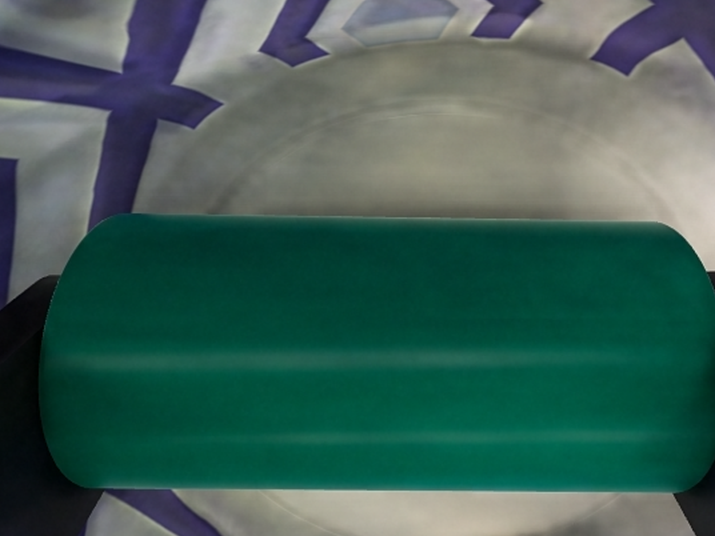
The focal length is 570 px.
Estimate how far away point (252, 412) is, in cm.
4.9
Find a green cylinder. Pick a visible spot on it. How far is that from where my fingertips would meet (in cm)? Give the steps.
Where the fingertips would meet: at (390, 321), depth ~ 7.1 cm
Green cylinder: at (467, 362), depth ~ 4.9 cm
Ahead = object depth - fingertip depth = 4.9 - 7.1 = -2.2 cm
Right of the fingertips ~ 0.7 cm
Down from the fingertips ~ 0.0 cm
Straight-line distance = sqrt(ahead**2 + right**2 + down**2) = sqrt((-2.2)**2 + 0.7**2 + 0.0**2) = 2.3 cm
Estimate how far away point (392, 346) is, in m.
0.049
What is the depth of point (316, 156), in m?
0.080
